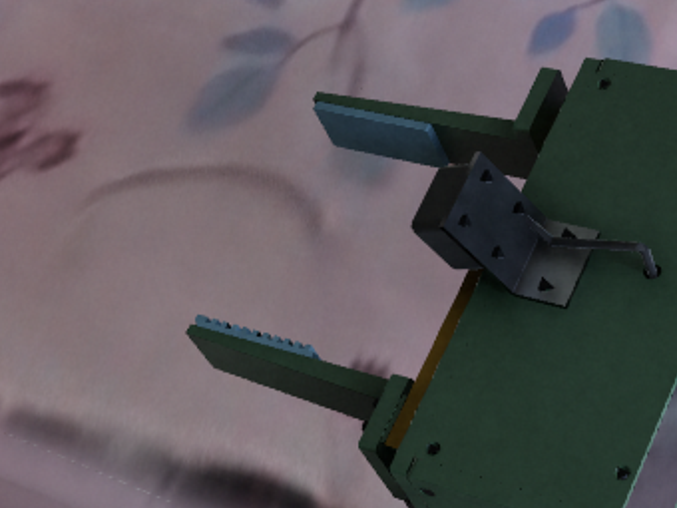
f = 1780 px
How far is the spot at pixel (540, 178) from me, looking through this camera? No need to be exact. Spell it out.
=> fifty-five centimetres
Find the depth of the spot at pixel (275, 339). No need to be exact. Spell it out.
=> fifty-six centimetres
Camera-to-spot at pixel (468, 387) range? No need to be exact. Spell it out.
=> fifty-two centimetres
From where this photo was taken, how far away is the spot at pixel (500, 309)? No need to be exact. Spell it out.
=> fifty-three centimetres
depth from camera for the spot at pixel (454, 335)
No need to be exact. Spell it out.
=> fifty-three centimetres
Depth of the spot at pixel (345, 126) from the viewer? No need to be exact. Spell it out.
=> sixty-one centimetres
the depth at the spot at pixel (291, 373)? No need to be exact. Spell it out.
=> fifty-six centimetres
